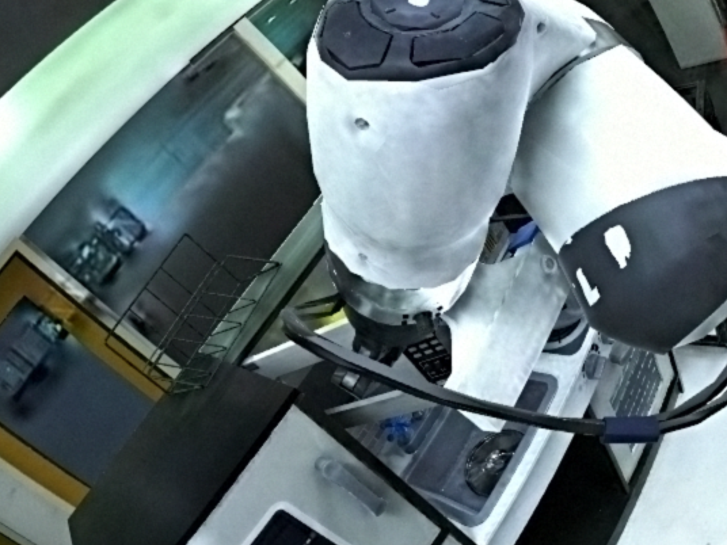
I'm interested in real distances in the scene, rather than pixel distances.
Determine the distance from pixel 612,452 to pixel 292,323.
Approximately 0.882 metres.
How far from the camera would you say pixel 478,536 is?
Close to 0.611 metres.
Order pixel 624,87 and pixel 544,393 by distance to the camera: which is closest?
Pixel 624,87, I think.
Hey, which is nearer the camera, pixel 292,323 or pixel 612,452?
Pixel 292,323, by the look of it.
